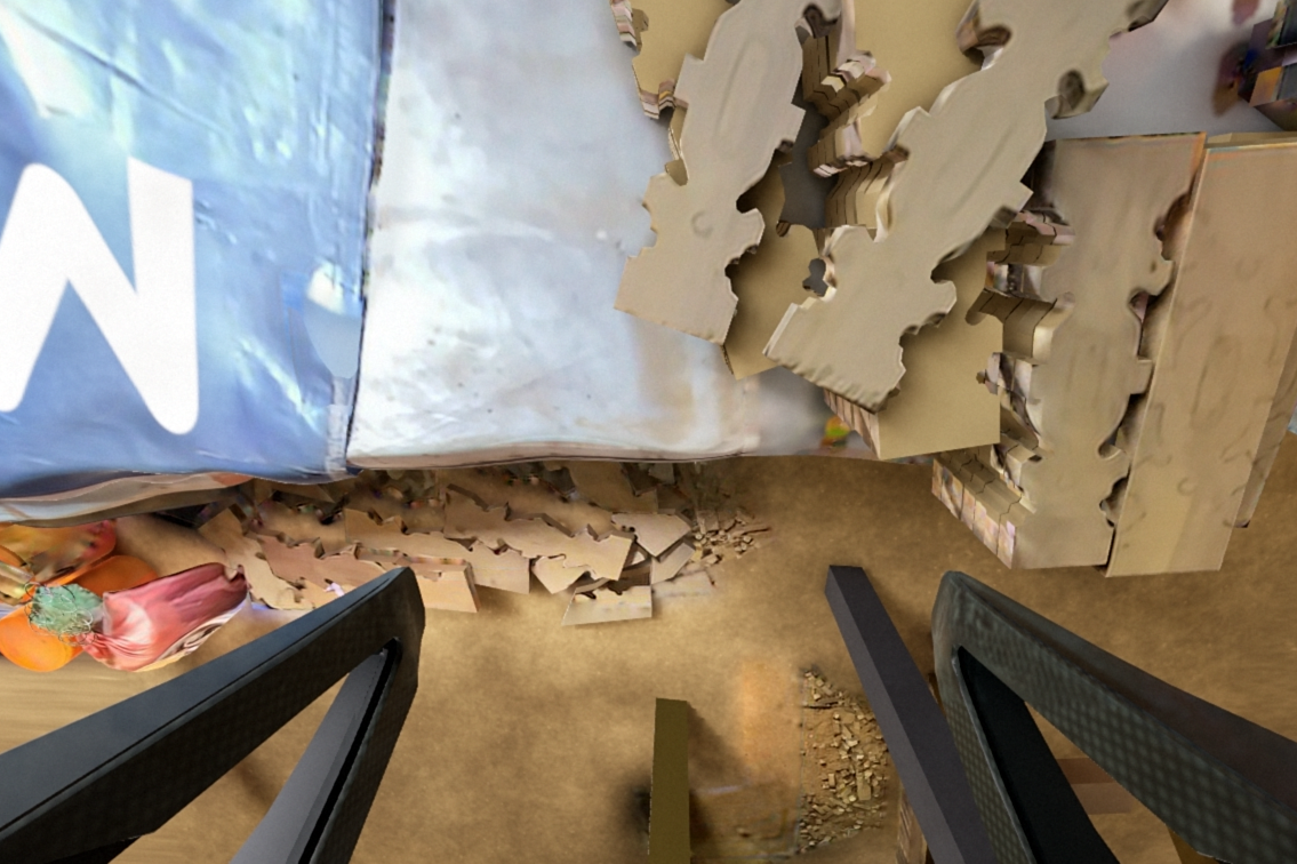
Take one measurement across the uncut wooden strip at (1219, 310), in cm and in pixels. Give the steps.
Real size ≈ 23.2 cm
Opposite edges: (1135, 575), (1272, 144)
Size in pixels = √((1272 − 1135)² + (575 − 144)²) = 452 px
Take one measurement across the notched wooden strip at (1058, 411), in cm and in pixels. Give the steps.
Real size ≈ 23.1 cm
Opposite edges: (1022, 568), (1123, 136)
Size in pixels = √((1123 − 1022)² + (568 − 136)²) = 444 px
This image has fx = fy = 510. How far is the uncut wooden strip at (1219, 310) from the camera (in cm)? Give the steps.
Distance = focal length × real size / size in pixels = 510 × 23.2 / 452 = 26.2 cm
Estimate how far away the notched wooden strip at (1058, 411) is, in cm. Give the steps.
Distance = focal length × real size / size in pixels = 510 × 23.1 / 444 = 26.5 cm
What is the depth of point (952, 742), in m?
0.423
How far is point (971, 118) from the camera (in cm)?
21.6
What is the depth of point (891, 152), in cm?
22.5
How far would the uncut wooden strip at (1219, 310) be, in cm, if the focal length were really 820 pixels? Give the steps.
Distance = focal length × real size / size in pixels = 820 × 23.2 / 452 = 42.1 cm
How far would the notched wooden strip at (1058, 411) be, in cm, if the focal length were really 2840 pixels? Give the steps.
Distance = focal length × real size / size in pixels = 2840 × 23.1 / 444 = 147.8 cm
